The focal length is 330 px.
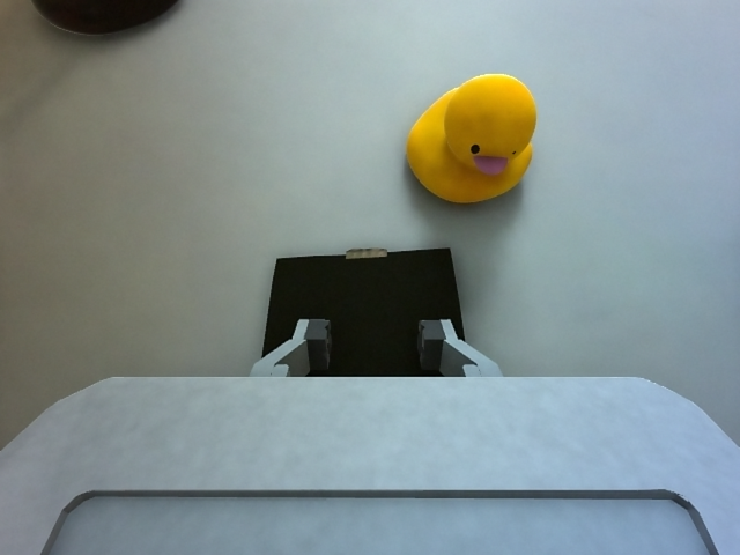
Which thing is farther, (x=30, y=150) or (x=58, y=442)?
(x=30, y=150)

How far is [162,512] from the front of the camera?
7.6 centimetres

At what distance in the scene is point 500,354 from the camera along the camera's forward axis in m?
0.17

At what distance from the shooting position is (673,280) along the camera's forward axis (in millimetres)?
179

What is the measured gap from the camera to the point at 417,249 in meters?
0.18

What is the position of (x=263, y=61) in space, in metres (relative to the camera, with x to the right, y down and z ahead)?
(-0.074, -0.149, 0.227)

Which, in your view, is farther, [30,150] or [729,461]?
[30,150]

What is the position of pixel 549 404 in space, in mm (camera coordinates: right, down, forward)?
(55, 39, 100)

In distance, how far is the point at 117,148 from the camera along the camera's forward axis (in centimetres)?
20.6

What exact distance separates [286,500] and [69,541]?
0.05 m

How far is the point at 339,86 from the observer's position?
8.67 inches

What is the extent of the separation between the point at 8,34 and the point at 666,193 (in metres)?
0.46

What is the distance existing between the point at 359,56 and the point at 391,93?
39mm

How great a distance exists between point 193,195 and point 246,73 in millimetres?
97

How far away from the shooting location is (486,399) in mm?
102

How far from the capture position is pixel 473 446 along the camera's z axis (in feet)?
0.29

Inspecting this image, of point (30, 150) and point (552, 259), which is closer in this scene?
point (552, 259)

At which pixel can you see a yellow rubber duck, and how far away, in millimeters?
[448,152], 172 millimeters
